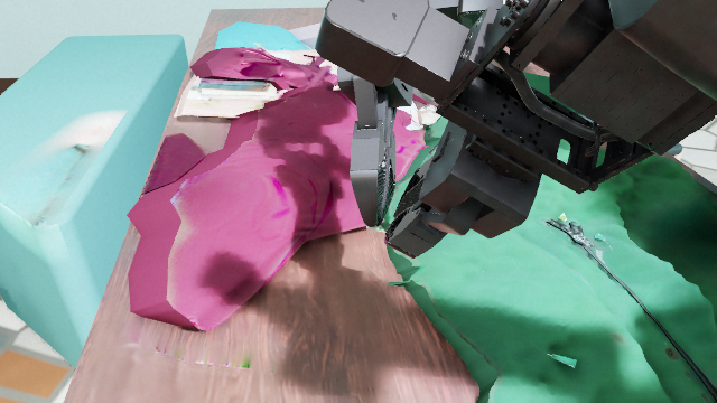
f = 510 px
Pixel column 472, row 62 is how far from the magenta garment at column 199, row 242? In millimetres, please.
About 423 millimeters
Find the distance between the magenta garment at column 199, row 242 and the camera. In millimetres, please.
About 572 millimeters
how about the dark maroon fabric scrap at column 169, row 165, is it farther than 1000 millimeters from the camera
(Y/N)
N
